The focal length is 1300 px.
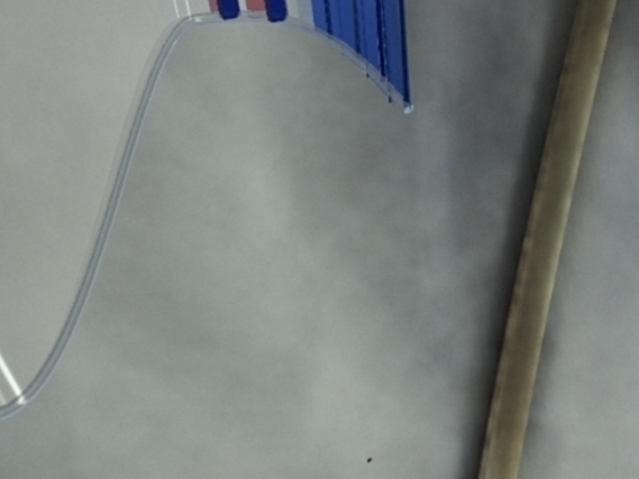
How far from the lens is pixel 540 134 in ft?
0.57

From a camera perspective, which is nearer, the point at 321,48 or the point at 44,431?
the point at 321,48

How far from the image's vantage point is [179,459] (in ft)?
0.63

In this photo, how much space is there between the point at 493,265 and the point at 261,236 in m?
0.03

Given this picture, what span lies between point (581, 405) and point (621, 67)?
0.166 feet

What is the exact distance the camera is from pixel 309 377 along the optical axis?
0.19 metres

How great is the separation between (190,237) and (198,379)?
2.2 centimetres

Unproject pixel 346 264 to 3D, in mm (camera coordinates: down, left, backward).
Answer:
(3, -4, -181)

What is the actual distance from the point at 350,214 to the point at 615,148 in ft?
0.12

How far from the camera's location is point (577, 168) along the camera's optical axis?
0.17m

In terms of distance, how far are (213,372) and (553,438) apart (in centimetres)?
5.1

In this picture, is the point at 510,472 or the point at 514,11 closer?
the point at 514,11

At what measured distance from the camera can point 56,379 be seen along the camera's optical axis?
0.618 feet

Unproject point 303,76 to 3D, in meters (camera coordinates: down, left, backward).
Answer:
(-0.021, 0.002, -0.171)

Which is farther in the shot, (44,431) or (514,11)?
(44,431)

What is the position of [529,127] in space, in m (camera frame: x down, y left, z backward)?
(-0.015, -0.028, -0.173)

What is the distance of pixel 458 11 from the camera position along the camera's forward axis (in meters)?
0.17

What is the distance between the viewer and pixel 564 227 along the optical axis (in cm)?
17.4

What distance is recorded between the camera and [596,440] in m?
0.19

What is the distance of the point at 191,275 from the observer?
182 mm
